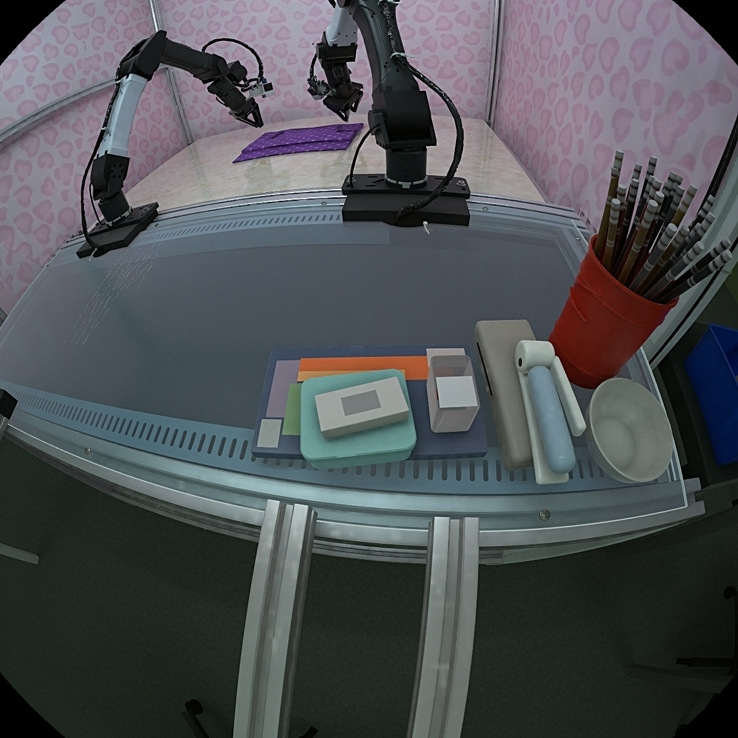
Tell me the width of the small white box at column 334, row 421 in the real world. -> 3.0 cm.
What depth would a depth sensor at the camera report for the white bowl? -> 22.1 cm.
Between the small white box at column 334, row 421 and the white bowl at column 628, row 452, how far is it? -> 25.5 cm.
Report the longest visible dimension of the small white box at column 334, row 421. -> 5.8 cm.
